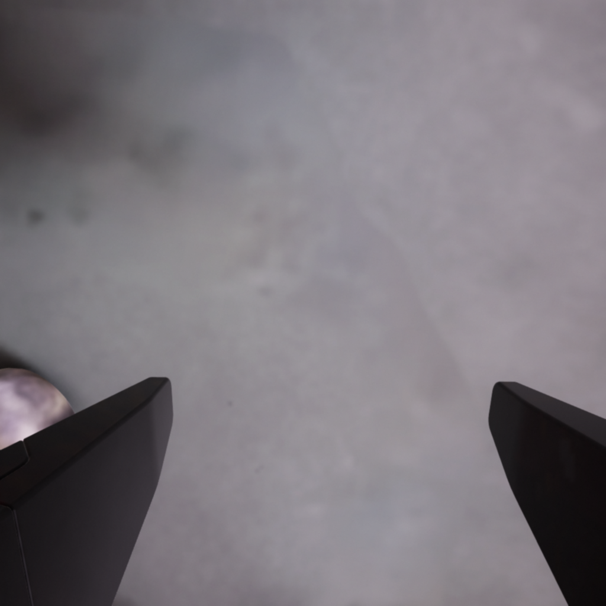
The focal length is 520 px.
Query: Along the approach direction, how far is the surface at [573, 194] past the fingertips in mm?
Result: 83 mm
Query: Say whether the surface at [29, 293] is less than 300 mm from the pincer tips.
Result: yes
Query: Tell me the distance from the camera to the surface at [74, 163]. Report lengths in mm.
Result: 183 mm
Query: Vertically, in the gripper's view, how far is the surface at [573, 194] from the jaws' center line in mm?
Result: up: 33 mm
